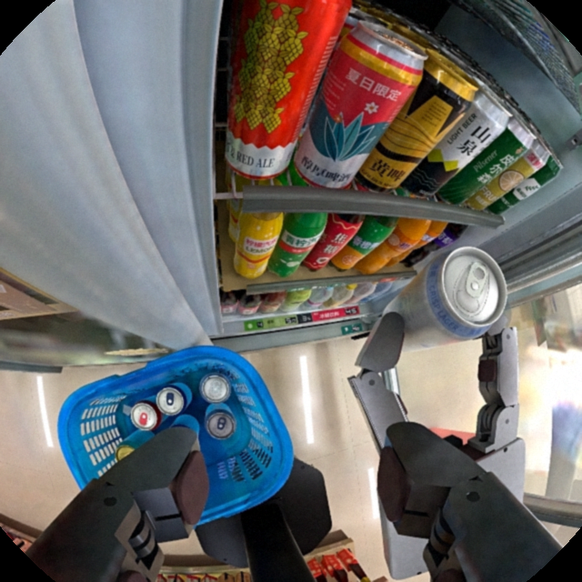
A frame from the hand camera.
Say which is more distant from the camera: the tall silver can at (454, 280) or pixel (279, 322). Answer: pixel (279, 322)
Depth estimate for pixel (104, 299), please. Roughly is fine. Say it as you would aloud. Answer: eleven centimetres
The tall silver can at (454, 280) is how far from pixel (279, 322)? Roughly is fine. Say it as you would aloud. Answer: sixty-four centimetres
